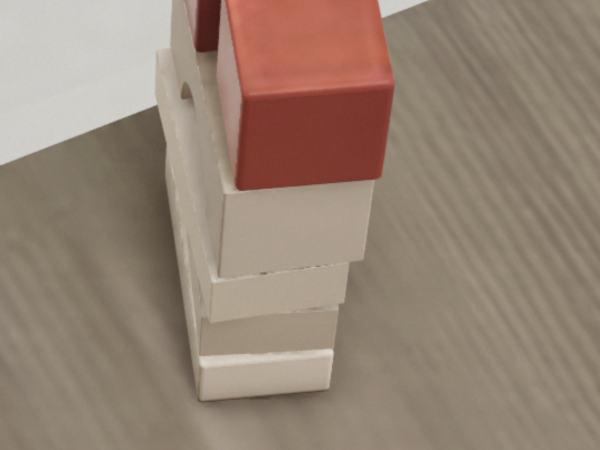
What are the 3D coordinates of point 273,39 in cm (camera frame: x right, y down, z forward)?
(-0.5, -3.4, 57.8)

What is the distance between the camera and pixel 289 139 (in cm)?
58.4

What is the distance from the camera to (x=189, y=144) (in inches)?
25.17

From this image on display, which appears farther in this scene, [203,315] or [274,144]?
[203,315]

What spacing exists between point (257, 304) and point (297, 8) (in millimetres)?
75

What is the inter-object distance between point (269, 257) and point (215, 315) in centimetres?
2.1

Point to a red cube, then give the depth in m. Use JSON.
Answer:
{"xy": [295, 87], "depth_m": 0.572}

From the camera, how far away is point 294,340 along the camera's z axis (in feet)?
2.116

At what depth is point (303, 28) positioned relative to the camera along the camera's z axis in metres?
0.580

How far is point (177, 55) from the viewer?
0.643 metres

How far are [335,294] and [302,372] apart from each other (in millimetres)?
27

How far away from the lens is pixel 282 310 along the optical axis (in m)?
0.635

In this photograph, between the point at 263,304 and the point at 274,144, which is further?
the point at 263,304

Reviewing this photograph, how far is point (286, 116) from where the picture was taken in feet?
1.895

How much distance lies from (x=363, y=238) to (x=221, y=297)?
0.032 meters

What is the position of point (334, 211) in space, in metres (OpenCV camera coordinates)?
(0.007, -0.003, 0.608)

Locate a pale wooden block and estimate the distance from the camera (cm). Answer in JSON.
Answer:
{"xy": [186, 156], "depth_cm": 63.7}

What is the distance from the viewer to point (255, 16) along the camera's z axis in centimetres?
58.1

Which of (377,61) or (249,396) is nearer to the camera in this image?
(377,61)
